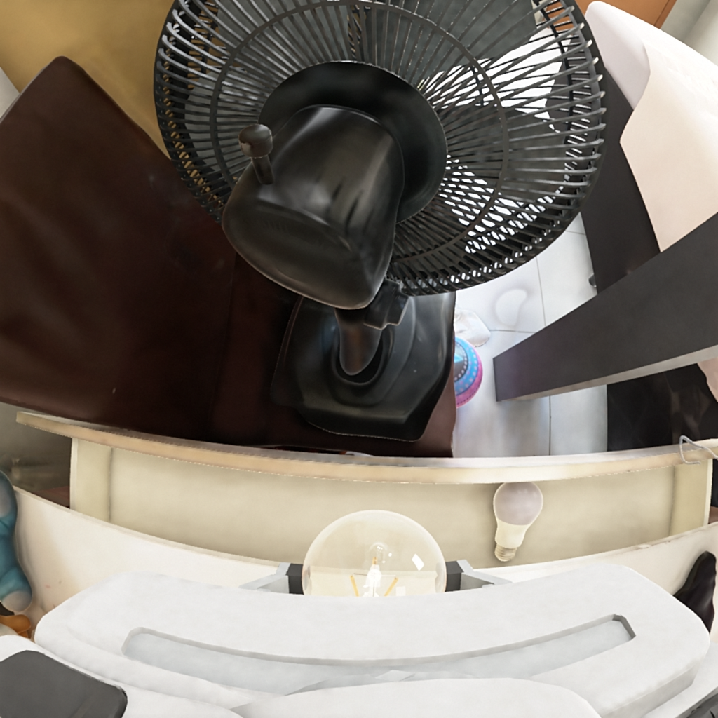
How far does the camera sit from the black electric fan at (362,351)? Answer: Approx. 0.373 m.
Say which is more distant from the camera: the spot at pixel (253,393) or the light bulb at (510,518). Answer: The spot at pixel (253,393).
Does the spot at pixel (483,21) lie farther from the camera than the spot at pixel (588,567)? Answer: Yes.
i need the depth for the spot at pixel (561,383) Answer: Approx. 0.651 m.
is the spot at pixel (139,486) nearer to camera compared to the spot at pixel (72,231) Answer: No.
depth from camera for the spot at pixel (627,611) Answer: Approx. 0.066 m.
